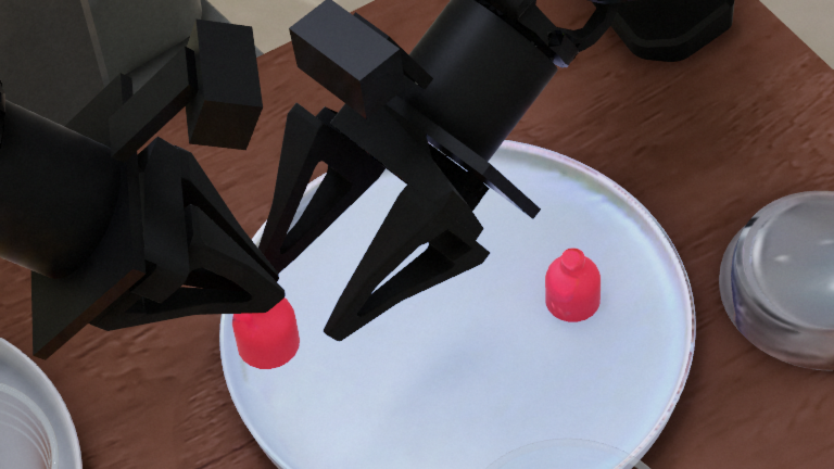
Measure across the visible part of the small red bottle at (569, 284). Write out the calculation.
True size ≈ 2.8 cm
Endpoints: (545, 284), (600, 284)
Size in pixels = 600 - 545 = 55 px
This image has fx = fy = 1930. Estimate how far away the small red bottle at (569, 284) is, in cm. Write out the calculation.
Depth = focal length · true size / size in pixels = 1930 · 2.8 / 55 = 98.3 cm
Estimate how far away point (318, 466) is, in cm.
93.0
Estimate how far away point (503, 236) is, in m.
1.010
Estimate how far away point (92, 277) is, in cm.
74.0
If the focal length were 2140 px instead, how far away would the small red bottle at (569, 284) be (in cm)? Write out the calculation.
Depth = focal length · true size / size in pixels = 2140 · 2.8 / 55 = 108.9 cm
